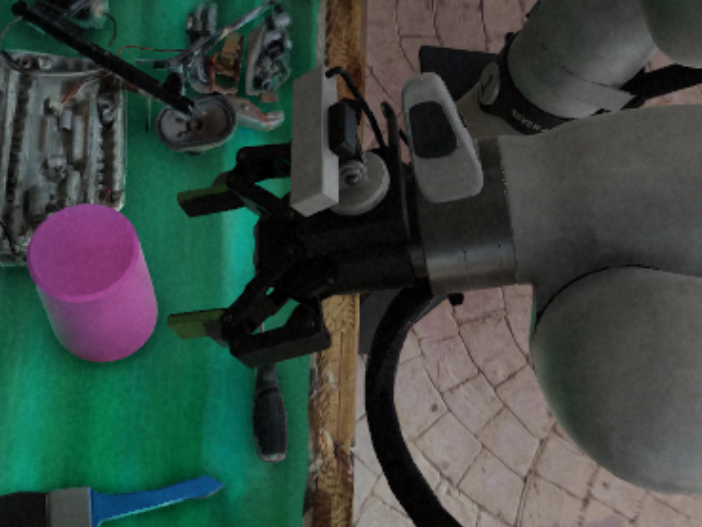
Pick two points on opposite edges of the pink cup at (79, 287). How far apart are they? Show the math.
Actual span ≈ 9.2 cm
Edges: (42, 300), (146, 265)
Span in pixels = √((146 − 42)² + (300 − 265)²) = 110 px
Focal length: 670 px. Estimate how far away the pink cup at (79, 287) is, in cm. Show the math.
Depth = focal length × actual span ÷ span in pixels = 670 × 9.2 ÷ 110 = 56.0 cm
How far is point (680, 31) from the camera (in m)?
0.453
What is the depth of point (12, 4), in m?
0.781
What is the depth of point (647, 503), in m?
1.531
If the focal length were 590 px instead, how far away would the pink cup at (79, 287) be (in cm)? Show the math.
Depth = focal length × actual span ÷ span in pixels = 590 × 9.2 ÷ 110 = 49.3 cm
